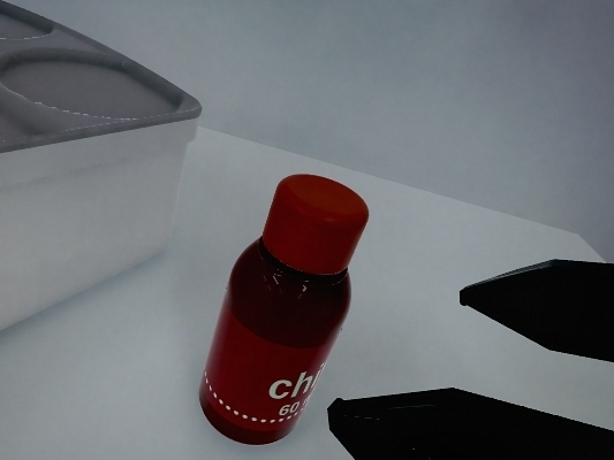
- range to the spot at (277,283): 0.145m
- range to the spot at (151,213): 0.229m
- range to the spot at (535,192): 0.507m
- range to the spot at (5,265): 0.168m
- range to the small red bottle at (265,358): 0.153m
